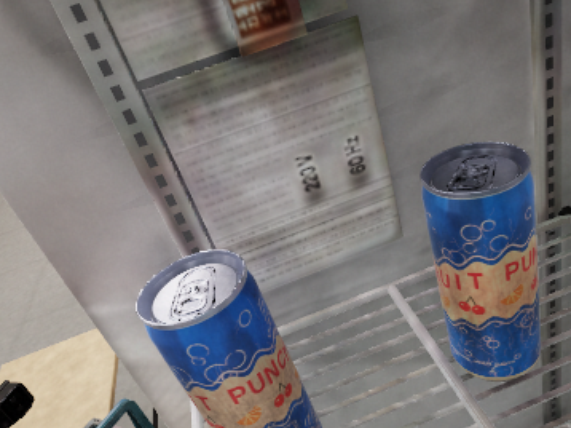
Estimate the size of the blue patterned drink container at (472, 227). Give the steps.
Actual span ~ 13.6 cm
Opposite edges: (473, 142), (493, 381)
Span in the image = sqrt((493 - 473)**2 + (381 - 142)**2) = 240 px
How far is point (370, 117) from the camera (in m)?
0.327
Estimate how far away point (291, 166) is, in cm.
32.9
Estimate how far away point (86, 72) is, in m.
0.272
